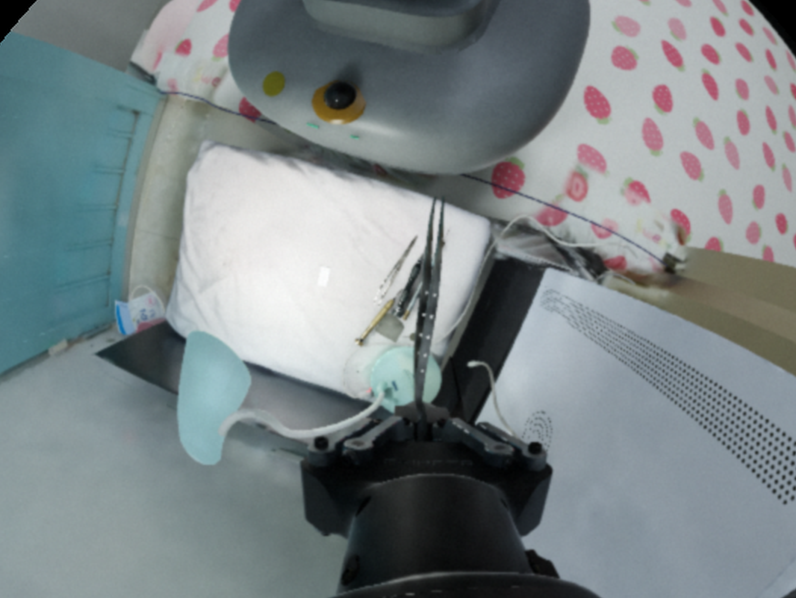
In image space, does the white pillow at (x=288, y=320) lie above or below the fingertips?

above

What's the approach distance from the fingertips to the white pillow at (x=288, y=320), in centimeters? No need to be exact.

34 centimeters

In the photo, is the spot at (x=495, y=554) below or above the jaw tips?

below

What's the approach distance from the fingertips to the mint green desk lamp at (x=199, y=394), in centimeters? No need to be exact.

5 centimeters

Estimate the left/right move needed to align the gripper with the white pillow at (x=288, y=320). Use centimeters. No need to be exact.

left: 21 centimeters

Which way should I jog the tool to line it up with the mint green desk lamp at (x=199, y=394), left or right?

left

